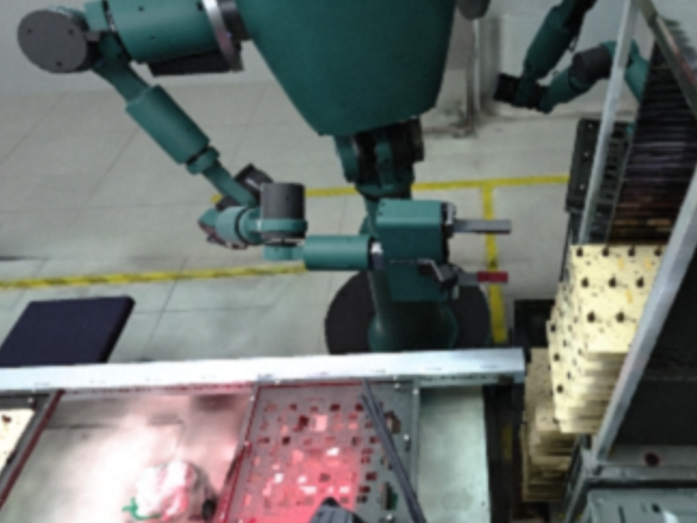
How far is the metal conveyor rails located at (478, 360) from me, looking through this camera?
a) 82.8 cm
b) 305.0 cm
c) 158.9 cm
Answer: a) 82.8 cm
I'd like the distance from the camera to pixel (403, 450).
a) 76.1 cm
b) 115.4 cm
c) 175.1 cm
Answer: a) 76.1 cm
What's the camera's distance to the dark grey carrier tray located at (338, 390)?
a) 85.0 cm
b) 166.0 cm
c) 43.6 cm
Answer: a) 85.0 cm
